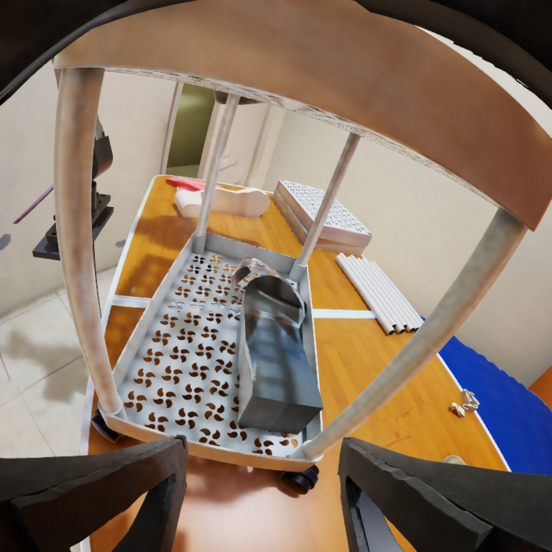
The tube located at (486,267) has a depth from the camera of 3.5in.
Looking down the gripper's axis, the fingertips are behind the point at (420,451) by 8.5in.
In the pointing direction, the distance still to close between the jaws and the sandal located at (272,386) is 5.5in.
In the gripper's frame, the tube located at (486,267)'s up/down displacement from the approach line is 2.4in up.
Measured left/right from the fingertips, the tube located at (486,267) sits 3.5in to the right.
Right now, the point at (365,369) is 14.5in from the gripper tips.
